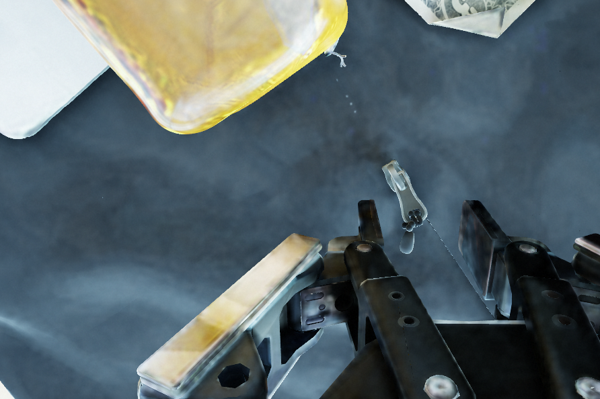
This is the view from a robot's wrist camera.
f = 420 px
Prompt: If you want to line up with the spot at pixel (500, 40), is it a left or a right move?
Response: right

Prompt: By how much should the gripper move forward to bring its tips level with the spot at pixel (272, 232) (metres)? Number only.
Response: 0.021

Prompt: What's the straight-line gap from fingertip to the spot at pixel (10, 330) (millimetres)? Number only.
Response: 203

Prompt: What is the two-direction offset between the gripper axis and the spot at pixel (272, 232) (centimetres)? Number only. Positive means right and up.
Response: (-6.5, -1.7)

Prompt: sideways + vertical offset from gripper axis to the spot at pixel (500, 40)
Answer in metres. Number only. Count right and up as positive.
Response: (0.032, 0.069)

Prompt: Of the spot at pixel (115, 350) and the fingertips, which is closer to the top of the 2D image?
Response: the fingertips

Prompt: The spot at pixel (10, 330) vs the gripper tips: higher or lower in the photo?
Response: lower

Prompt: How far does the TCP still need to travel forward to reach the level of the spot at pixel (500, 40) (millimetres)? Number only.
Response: 23

